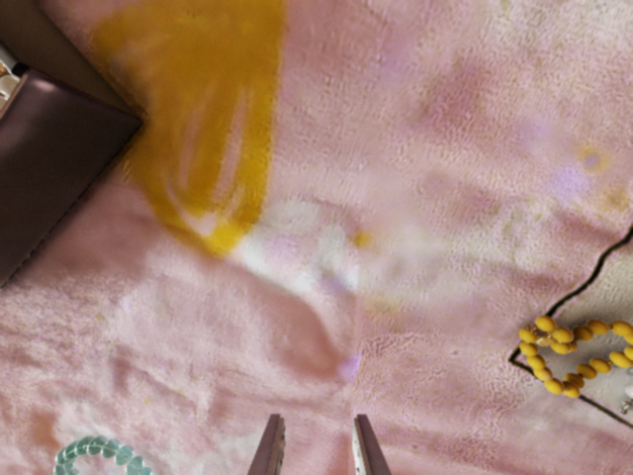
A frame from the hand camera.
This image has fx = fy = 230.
Is it the yellow bead bracelet at (568,338) or the spot at pixel (3,210) that's closer to the camera?
Answer:
The nearer to the camera, of the yellow bead bracelet at (568,338) and the spot at pixel (3,210), is the spot at pixel (3,210).
Say how far the spot at pixel (550,361) is from the teal bead bracelet at (104,448).
Answer:
Measured point to point, the spot at pixel (550,361) and the teal bead bracelet at (104,448) are 0.303 metres apart.
Does the spot at pixel (84,232) lie farther from the camera than the teal bead bracelet at (104,448)? Yes or no?
Answer:
no
The spot at pixel (512,220) and the spot at pixel (233,66): which of them is farther from the lens?
Answer:
For the spot at pixel (512,220) versus the spot at pixel (233,66), the deeper object is the spot at pixel (512,220).
Tell me the distance between the camera and the spot at pixel (610,46).
Answer:
The camera's distance to the spot at pixel (610,46) comes out to 0.102 metres.
Is it the spot at pixel (37,3) or the spot at pixel (550,361) that's farther from the camera?
Answer:
Of the spot at pixel (37,3) and the spot at pixel (550,361), the one farther from the camera is the spot at pixel (550,361).
